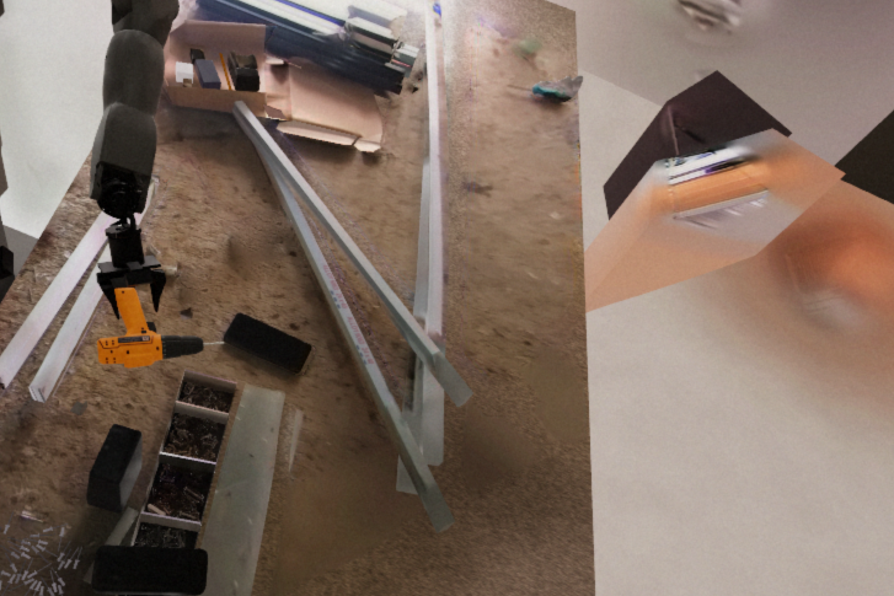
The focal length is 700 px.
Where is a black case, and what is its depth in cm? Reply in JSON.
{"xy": [148, 578], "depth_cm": 106.8}
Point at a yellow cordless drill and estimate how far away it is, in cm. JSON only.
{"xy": [140, 342], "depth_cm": 129.7}
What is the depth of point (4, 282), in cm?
184.4
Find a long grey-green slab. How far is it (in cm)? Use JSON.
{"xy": [258, 404], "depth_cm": 130.2}
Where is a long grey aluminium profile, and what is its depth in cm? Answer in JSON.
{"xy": [453, 377], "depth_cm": 139.2}
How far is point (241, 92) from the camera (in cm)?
170.6
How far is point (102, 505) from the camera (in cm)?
114.9
